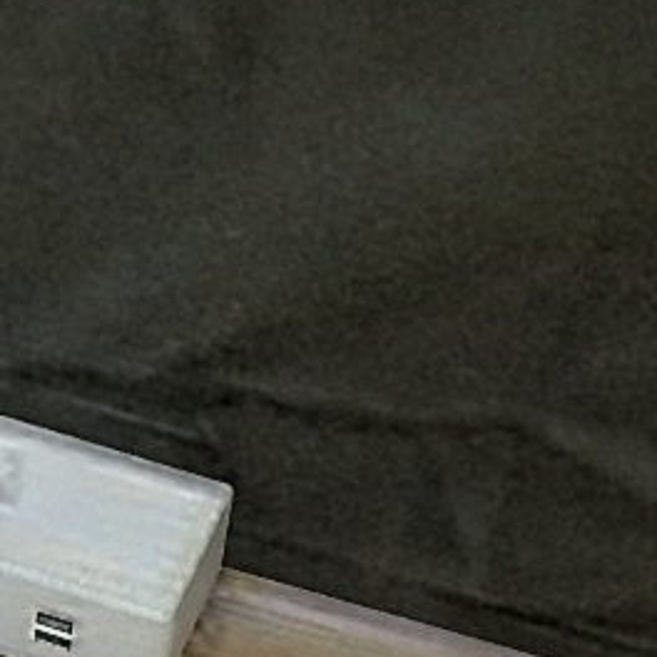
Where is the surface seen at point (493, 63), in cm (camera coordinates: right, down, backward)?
(5.1, -8.2, -46.0)

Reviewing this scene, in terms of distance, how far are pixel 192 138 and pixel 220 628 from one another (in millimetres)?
178

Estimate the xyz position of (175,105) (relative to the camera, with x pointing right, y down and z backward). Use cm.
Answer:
(-5.2, -7.6, -49.9)

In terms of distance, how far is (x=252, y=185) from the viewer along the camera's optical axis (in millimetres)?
508

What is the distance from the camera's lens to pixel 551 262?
1.619 ft

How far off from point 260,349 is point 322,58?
0.398 ft

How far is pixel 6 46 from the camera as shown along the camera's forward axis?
0.51 metres

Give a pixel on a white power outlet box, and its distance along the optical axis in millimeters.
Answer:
(95,568), 491 millimeters

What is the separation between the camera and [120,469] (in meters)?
0.53

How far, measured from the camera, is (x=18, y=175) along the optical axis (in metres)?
0.53

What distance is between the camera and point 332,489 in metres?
0.58

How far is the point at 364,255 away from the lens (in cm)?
51.2

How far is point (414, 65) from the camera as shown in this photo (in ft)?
1.53
